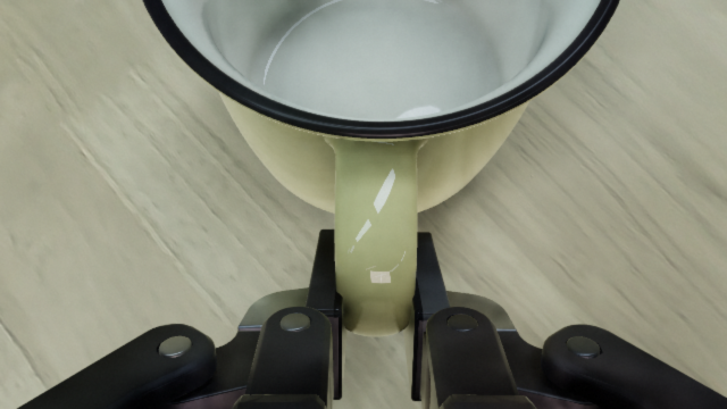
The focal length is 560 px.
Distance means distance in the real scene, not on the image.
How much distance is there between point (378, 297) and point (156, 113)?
0.403 ft

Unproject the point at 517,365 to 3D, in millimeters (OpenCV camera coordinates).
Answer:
(26, 27, 93)

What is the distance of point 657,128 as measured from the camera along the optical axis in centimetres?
18.9

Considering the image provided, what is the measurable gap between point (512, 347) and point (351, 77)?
10.8cm

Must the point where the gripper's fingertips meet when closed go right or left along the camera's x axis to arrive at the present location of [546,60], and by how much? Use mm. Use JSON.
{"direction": "right", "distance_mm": 30}

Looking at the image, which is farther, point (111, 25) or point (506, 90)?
point (111, 25)

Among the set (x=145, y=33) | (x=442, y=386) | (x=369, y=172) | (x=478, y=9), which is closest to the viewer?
(x=442, y=386)

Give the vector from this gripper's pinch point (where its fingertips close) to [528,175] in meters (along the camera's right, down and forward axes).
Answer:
(0.052, -0.025, 0.045)

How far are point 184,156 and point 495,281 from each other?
11.0 cm

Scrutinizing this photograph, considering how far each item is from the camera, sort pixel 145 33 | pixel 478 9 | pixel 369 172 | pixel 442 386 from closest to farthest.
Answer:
pixel 442 386, pixel 369 172, pixel 478 9, pixel 145 33

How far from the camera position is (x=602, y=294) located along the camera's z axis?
0.176 metres

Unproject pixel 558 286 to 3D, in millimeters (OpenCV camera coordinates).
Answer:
(62, 26, 176)

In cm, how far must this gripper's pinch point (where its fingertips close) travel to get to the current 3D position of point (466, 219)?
5.3

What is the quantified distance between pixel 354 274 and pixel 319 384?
27 mm

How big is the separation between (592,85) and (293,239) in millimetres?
115

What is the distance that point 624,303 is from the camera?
0.175 m

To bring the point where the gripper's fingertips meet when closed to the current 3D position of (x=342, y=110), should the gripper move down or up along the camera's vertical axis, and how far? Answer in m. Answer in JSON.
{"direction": "up", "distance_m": 0.045}

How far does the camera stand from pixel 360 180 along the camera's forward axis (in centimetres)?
10.3

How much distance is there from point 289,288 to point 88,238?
0.067 metres

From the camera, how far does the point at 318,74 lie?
0.180 m

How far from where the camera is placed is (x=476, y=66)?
181mm

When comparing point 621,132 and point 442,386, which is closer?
point 442,386

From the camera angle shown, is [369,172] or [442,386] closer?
[442,386]

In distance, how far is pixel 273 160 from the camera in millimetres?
140

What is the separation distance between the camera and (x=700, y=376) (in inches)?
6.69

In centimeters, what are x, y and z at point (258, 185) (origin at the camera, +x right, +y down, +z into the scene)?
(-3.5, -0.6, 18.4)

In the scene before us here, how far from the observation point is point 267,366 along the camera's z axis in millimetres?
84
